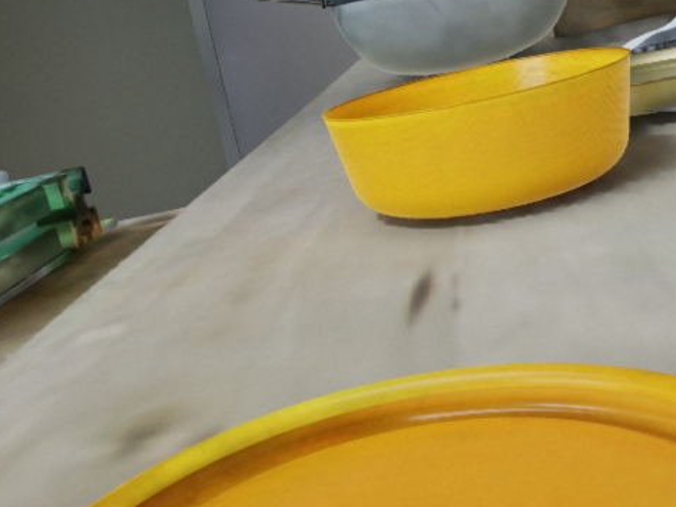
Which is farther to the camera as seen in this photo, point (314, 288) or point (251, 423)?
point (314, 288)

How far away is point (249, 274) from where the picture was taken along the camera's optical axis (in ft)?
0.70

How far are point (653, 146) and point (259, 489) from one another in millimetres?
176

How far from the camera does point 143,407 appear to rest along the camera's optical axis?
14.9 cm

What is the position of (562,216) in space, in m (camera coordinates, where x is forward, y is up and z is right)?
(0.200, 0.008, 0.047)

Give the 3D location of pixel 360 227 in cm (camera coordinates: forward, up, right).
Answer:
(23.4, 0.7, 0.5)

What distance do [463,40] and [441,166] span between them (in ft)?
1.00

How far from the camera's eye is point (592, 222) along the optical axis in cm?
19.1

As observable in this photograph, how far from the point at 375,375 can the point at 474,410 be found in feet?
0.09

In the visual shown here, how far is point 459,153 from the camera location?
7.90 inches

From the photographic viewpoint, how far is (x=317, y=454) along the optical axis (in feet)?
0.36

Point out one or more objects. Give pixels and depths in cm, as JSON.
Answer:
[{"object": "whisk", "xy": [324, 2], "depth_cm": 53.2}, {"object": "orange container", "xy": [474, 119], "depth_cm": 19.7}, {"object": "bowl", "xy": [413, 30], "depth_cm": 49.0}]

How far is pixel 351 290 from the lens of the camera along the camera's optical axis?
18.4cm

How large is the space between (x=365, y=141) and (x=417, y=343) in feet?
0.24

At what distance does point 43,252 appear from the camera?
1.639ft

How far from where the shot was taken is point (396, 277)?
0.19 metres

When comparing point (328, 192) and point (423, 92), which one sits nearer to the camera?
point (423, 92)

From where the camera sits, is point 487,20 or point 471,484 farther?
point 487,20
